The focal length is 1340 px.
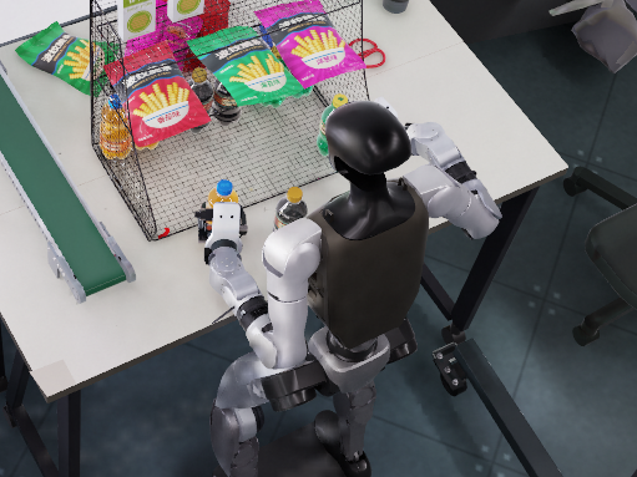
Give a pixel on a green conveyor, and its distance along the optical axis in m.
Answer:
(51, 211), 2.488 m

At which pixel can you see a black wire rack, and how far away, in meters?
(91, 99), 2.569 meters

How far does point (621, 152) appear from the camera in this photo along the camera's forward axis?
3894mm

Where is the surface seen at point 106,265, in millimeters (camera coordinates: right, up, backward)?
(-386, -50, -2433)

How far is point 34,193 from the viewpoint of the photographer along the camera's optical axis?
2.506 metres

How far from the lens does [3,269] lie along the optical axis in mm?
2485

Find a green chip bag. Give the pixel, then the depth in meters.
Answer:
[72, 61], 2.765 meters

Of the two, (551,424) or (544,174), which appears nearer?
(544,174)

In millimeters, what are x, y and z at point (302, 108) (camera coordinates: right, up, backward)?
(-34, 273, -2808)

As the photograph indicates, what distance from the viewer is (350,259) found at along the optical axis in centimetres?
217.9

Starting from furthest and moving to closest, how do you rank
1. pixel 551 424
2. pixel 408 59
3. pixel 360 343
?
pixel 551 424 > pixel 408 59 > pixel 360 343

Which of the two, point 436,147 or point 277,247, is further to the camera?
point 436,147

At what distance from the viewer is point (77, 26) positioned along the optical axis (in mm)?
2861

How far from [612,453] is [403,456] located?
530 mm

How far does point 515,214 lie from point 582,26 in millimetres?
1214

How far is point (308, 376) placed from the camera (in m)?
2.463

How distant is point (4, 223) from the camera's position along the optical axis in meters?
2.545

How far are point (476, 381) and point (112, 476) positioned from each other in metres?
0.885

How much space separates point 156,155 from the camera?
2687mm

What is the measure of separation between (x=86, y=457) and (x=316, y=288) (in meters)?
1.087

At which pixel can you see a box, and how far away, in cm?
(138, 0), 233.2 cm
